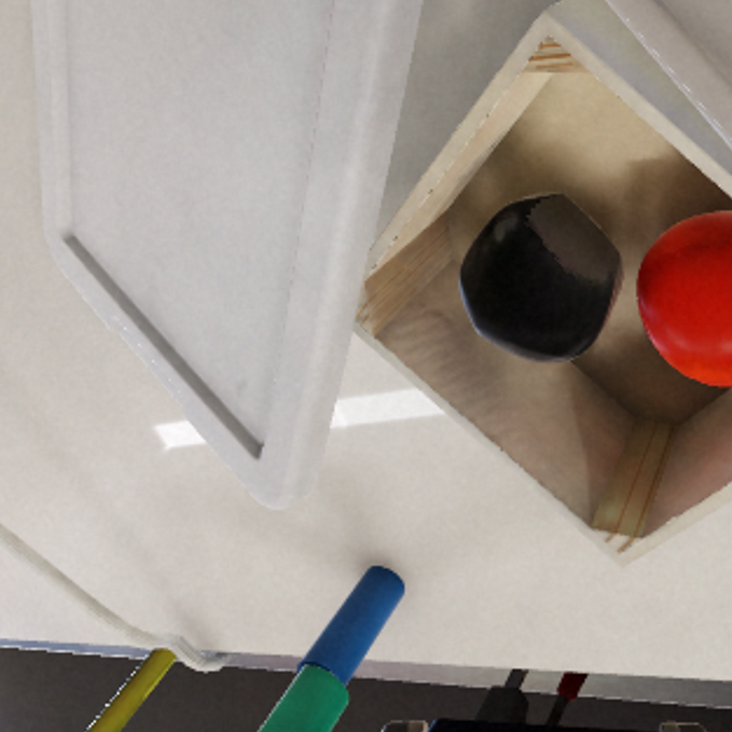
The camera is separated from point (333,225) by two hundred forty-six millimetres.
Looking through the camera, point (415,141) is about three hundred one millimetres away.
Of the two, point (132,10) and point (569,239), the one nearest the camera is point (569,239).
The estimated depth of point (33,111) from the camera is four hundred ten millimetres.
The distance from the camera to point (590,653) is four hundred fifteen millimetres.
The depth of point (178,274) is three hundred forty-eight millimetres.
